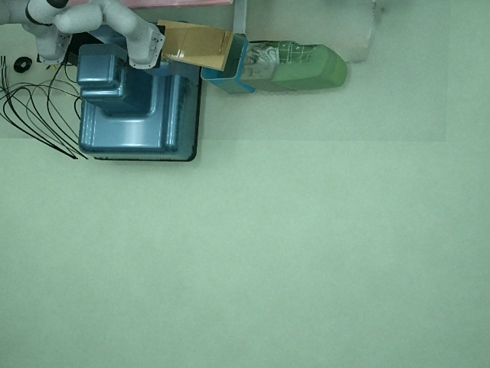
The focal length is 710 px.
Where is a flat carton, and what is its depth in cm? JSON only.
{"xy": [192, 37], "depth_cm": 363.3}
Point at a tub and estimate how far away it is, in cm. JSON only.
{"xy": [248, 68], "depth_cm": 362.5}
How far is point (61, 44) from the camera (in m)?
3.479
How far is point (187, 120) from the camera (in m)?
3.752
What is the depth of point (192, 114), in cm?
380.9
